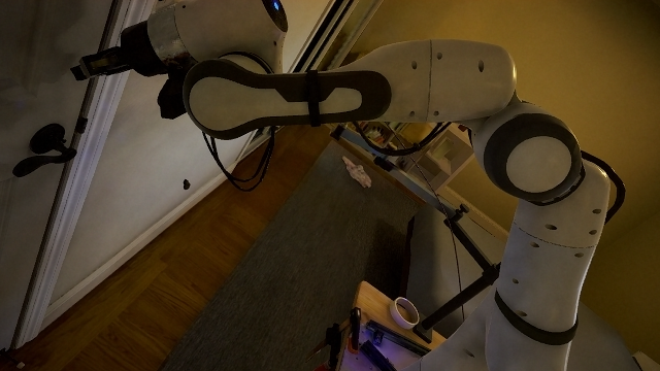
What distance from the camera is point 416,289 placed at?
6.384ft

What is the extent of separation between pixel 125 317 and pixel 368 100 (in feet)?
4.637

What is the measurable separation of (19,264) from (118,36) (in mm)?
616

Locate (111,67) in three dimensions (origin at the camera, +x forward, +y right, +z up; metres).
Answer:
(0.553, -0.319, 0.173)

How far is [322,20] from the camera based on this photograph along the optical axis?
1.866 m

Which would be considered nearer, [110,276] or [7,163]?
[7,163]

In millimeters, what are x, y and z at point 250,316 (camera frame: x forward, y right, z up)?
(1737, -367, -604)

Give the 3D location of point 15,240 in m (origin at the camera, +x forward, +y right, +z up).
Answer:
(0.809, -0.672, -0.118)

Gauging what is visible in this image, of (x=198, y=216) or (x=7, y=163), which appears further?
(x=198, y=216)

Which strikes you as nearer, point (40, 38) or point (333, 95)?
point (333, 95)

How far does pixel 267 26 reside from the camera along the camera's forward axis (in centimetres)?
49.3

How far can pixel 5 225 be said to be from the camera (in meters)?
0.747

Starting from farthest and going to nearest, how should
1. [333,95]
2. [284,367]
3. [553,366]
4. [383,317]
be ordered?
[284,367] → [383,317] → [553,366] → [333,95]

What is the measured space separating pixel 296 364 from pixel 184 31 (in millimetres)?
1562

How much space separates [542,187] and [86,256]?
4.242ft

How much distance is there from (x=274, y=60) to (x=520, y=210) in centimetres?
41.4

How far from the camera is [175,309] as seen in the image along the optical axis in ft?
5.145

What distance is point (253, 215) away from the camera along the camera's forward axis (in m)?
2.250

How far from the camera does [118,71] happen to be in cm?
57.7

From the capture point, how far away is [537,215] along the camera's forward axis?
20.46 inches

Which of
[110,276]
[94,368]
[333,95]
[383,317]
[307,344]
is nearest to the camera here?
[333,95]

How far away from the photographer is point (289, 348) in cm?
173.3

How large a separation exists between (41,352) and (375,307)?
1084 mm
